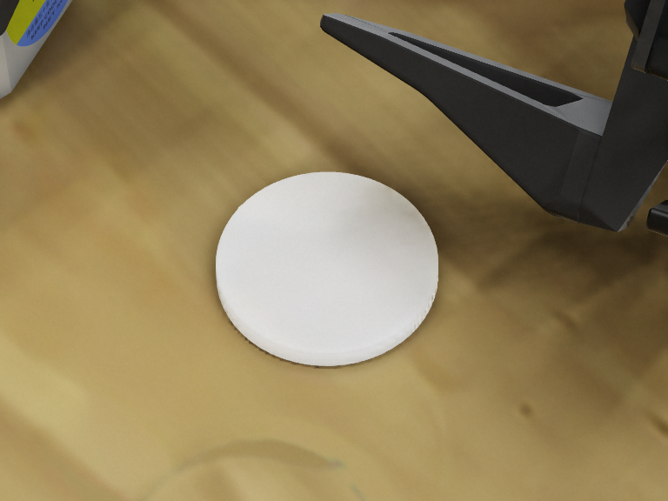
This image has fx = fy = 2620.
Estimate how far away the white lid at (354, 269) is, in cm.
63.4
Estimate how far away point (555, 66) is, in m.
0.69
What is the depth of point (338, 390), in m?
0.63
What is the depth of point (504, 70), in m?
0.61
